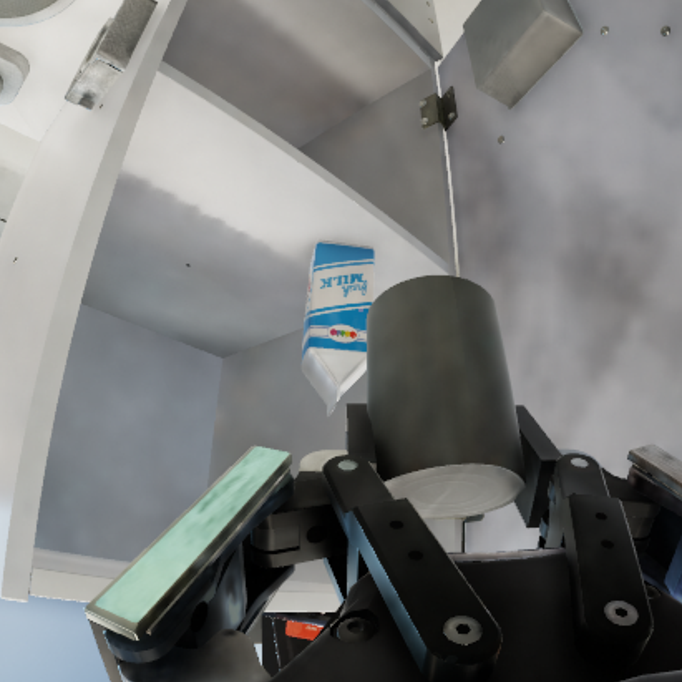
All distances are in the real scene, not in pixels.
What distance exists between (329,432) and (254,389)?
111 millimetres

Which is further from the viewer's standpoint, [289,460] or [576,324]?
[576,324]

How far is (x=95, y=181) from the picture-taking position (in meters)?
0.18

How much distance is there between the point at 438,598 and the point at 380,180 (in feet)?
1.42

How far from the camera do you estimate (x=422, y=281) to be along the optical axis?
16.2cm

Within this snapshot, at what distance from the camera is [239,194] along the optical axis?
0.31m

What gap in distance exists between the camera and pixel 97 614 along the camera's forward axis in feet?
0.22

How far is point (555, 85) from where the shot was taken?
0.31 meters

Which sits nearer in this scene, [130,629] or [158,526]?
[130,629]

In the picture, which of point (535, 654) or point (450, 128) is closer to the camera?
point (535, 654)

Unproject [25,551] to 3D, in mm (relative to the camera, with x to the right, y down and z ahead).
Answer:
(-93, 62, 134)

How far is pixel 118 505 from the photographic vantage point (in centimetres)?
41.9

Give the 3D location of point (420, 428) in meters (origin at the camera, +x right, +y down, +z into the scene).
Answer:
(0.020, 0.022, 0.135)

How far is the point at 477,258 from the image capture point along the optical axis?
369 millimetres

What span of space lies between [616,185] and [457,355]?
177mm

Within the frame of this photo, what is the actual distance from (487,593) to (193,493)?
0.44 m

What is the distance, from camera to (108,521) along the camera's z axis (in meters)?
0.41
